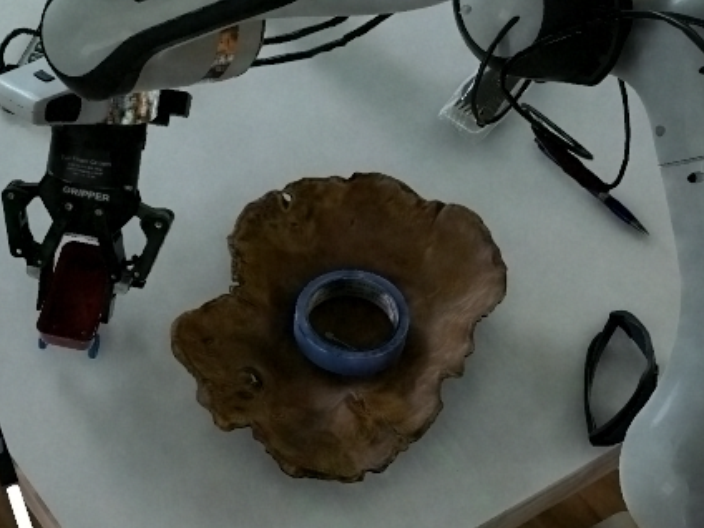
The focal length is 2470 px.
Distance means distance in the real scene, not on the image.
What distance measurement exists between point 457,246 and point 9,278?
1.258ft

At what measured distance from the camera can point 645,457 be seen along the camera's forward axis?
4.978 ft

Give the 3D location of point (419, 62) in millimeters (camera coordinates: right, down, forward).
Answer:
(62, -187, 2291)

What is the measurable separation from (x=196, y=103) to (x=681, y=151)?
31.31 inches

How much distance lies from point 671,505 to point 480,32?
0.317m

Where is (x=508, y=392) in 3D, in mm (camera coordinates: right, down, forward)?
(131, 108, 2064)

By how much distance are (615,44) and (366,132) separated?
72.3 centimetres

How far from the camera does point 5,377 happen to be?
203.9cm

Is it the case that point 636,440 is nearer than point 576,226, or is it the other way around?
point 636,440

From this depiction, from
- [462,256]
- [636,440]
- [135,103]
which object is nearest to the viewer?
[636,440]

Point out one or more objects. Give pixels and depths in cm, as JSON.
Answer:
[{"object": "red toy wagon", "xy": [80, 317], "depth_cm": 203.8}, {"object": "blue tape roll", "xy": [352, 359], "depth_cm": 202.4}, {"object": "wavy-edged wooden container", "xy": [248, 326], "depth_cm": 204.9}, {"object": "black sunglasses", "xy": [613, 437], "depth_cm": 202.2}]

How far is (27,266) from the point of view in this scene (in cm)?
201.8

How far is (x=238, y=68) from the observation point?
1882 millimetres

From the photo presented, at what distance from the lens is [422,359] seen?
2051 mm

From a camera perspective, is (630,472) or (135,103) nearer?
(630,472)

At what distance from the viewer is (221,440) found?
2015 millimetres

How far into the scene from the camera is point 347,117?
2.243 meters

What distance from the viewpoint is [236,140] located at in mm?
2217
